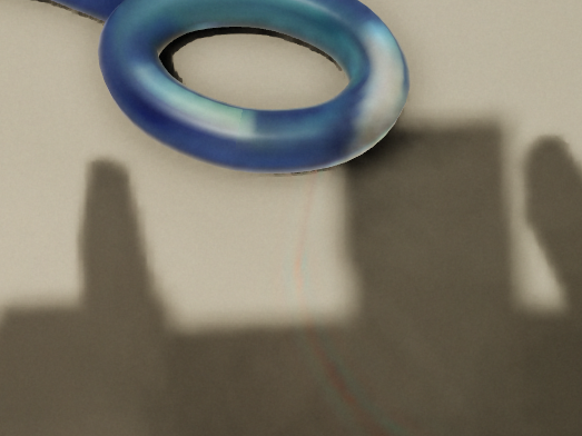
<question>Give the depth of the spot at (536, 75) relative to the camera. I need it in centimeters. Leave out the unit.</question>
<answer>14.9</answer>
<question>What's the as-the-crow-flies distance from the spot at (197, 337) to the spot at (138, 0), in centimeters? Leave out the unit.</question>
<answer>5.8</answer>
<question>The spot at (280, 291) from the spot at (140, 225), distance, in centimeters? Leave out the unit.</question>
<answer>2.7</answer>
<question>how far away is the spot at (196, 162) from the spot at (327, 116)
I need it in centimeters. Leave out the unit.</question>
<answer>2.7</answer>
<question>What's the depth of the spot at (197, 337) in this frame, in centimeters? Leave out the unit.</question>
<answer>13.5</answer>
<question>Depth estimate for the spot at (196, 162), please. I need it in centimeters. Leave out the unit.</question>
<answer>14.2</answer>
